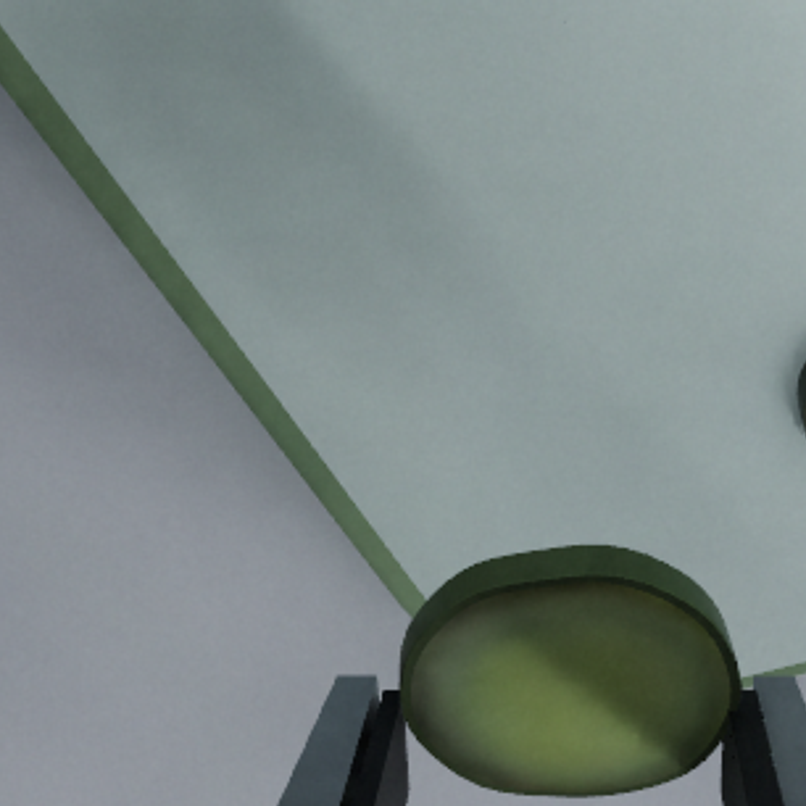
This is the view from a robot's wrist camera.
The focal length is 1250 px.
Operator: What's the minimum gripper opening that fits around the green cucumber slice seen at [549, 701]?
Robot: It measures about 0.032 m.
